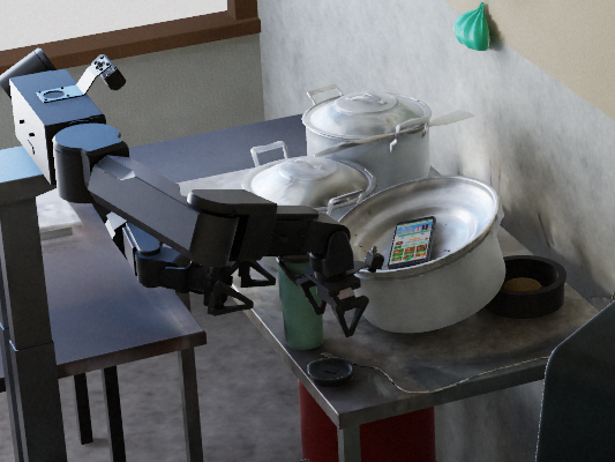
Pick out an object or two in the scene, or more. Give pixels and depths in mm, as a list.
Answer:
- steel spatula [327,151]: 4305 mm

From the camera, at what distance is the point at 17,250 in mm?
3930

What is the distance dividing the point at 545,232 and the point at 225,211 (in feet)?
3.889

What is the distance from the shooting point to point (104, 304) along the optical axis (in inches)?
181.10

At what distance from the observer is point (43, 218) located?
491.1 centimetres

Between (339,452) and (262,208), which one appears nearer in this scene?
(262,208)

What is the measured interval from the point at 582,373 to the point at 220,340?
8.634 feet

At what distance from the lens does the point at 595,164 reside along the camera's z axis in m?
4.178

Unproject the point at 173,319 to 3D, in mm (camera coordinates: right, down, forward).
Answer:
(-283, 187, 4521)

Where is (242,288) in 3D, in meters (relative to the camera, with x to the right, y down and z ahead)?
(-0.128, 0.113, 4.240)

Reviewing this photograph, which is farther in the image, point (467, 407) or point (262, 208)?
point (467, 407)

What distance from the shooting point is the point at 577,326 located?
4.025 metres

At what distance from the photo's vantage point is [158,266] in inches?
160.14

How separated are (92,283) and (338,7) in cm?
109.9

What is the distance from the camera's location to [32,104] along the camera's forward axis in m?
3.879

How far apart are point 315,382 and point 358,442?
0.439 feet

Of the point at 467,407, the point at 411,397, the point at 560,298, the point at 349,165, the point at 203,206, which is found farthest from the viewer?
the point at 467,407

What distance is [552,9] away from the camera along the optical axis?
4.222 metres
